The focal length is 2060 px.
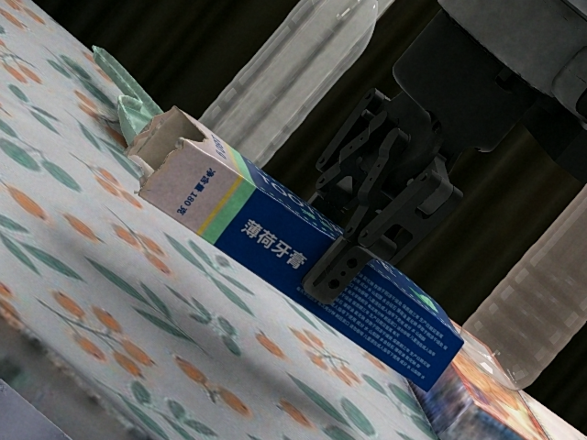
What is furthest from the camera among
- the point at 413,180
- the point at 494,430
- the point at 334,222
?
the point at 494,430

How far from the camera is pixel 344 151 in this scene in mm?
1205

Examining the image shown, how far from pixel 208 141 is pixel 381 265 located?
5.39 inches

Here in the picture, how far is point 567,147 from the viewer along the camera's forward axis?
1.154m

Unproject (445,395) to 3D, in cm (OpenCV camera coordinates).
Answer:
(10.5, 12.1, 141.9)

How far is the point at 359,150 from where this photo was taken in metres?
1.195

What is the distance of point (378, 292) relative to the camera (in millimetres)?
1192

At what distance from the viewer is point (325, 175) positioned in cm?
122.0

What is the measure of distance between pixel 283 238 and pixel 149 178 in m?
0.090

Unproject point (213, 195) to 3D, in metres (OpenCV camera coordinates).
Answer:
(-0.044, -0.013, 1.141)

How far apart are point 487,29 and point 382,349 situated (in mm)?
203

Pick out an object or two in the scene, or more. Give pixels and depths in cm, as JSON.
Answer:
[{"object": "blue toothpaste box", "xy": [418, 336], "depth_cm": 120.8}, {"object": "green dustpan", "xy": [130, 116], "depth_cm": 148.9}]

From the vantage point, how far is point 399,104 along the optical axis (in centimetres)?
119.7

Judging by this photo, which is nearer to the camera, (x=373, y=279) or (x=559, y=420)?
(x=373, y=279)

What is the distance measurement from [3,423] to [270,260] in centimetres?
41.2

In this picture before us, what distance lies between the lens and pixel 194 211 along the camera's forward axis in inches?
44.92

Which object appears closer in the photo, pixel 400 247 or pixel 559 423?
pixel 400 247

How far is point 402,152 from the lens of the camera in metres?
1.161
